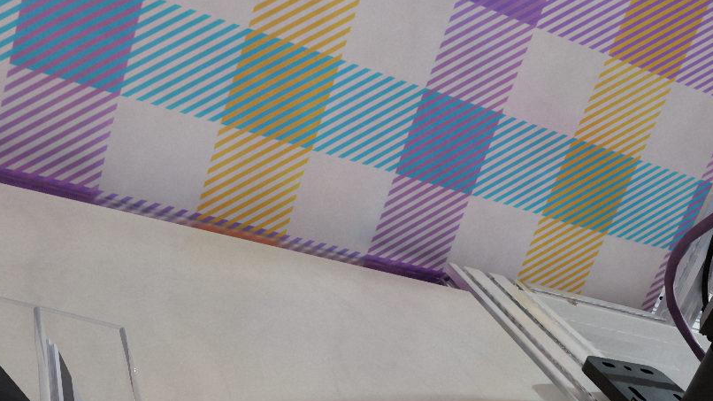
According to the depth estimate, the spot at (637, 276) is 74.3 centimetres from the camera.
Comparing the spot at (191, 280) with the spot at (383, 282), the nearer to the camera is the spot at (191, 280).
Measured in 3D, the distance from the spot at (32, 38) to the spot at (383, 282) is 35.0 centimetres.
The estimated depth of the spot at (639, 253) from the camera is 73.4 centimetres.
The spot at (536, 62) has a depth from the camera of 63.0 centimetres.
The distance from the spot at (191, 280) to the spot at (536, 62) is 40.1 centimetres.
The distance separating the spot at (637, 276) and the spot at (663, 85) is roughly 21.9 centimetres.
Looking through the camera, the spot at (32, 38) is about 51.4 centimetres away.
